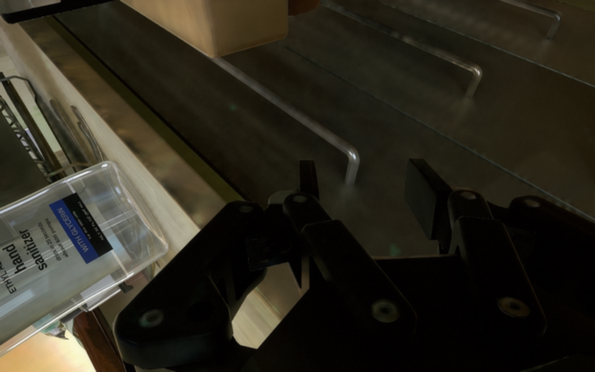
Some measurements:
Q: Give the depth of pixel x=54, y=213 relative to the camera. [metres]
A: Approximately 0.270m.
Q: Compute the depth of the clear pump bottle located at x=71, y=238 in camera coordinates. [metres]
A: It's roughly 0.267m from the lens.
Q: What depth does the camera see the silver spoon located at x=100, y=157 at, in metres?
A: Looks like 0.350m.
